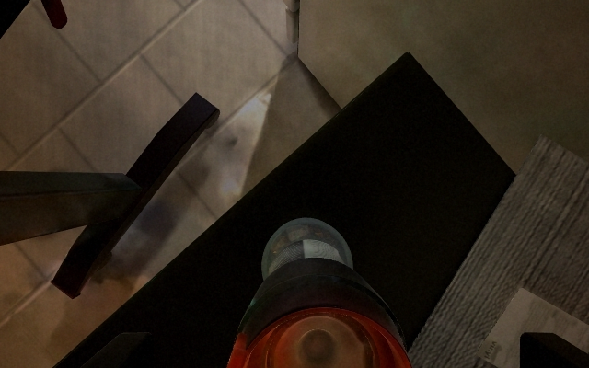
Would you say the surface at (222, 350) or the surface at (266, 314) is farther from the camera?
the surface at (222, 350)
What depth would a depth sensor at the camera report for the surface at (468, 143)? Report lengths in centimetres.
18.3 cm
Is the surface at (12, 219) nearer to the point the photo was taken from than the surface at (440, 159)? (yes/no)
no
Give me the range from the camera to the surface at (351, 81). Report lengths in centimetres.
68.5 cm
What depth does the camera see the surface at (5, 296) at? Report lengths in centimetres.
93.7 cm
